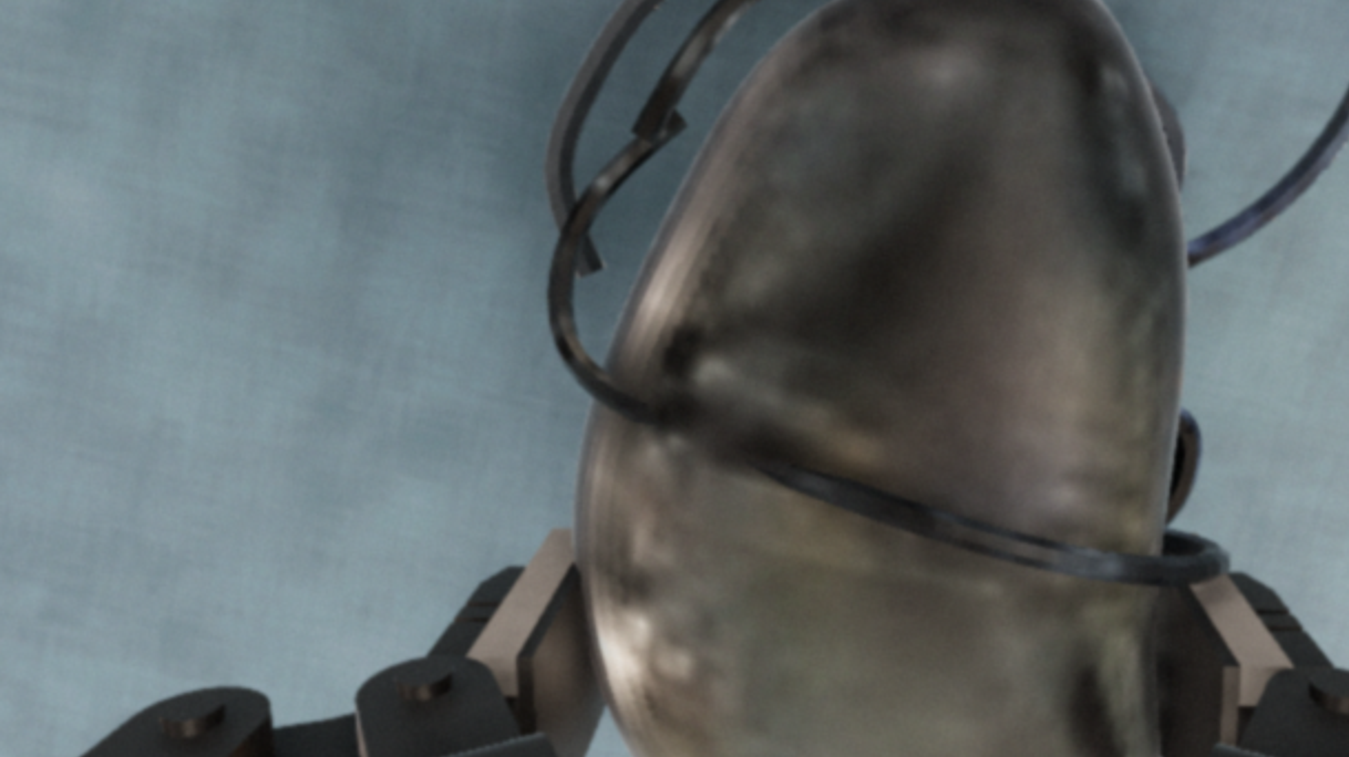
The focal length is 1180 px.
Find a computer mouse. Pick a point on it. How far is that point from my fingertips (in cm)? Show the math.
Where the fingertips would meet: pixel (871, 602), depth ≈ 15.1 cm
Computer mouse: pixel (845, 521), depth ≈ 11.7 cm
Ahead = object depth - fingertip depth = 11.7 - 15.1 = -3.4 cm
Right of the fingertips ≈ -0.4 cm
Down from the fingertips ≈ -1.7 cm
Total distance = √(ahead² + right² + down²) = √((-3.4)² + (-0.4)² + (-1.7)²) = 3.8 cm
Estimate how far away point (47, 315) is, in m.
0.197
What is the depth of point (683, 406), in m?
0.121
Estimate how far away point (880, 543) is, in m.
0.117
